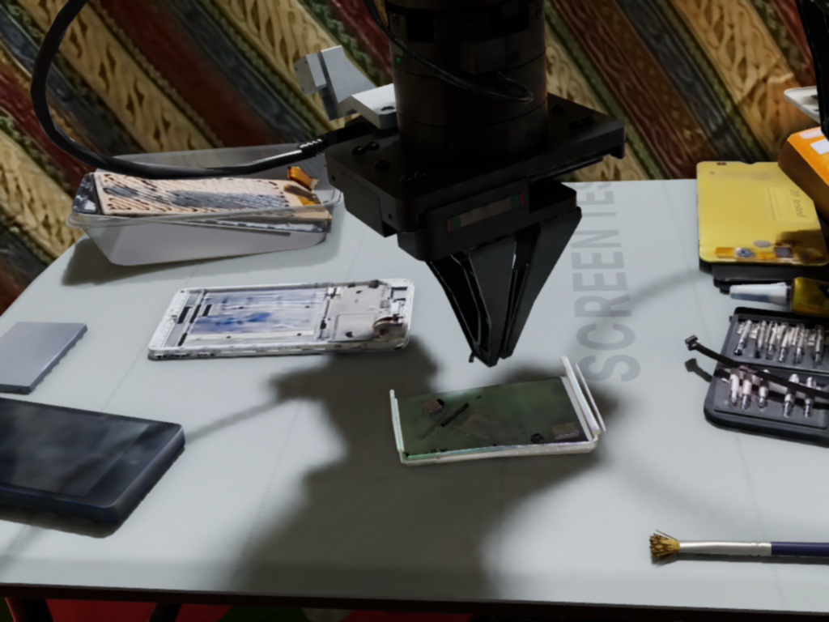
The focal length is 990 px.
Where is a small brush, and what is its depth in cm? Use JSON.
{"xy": [728, 547], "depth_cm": 35.2}
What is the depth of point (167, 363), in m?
0.502
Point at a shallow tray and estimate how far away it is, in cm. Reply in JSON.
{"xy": [523, 411], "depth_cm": 43.9}
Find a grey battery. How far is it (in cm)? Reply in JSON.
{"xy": [35, 355], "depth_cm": 51.0}
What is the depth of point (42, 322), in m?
0.541
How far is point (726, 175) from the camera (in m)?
0.633
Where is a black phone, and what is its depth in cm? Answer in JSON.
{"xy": [52, 438], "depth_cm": 43.2}
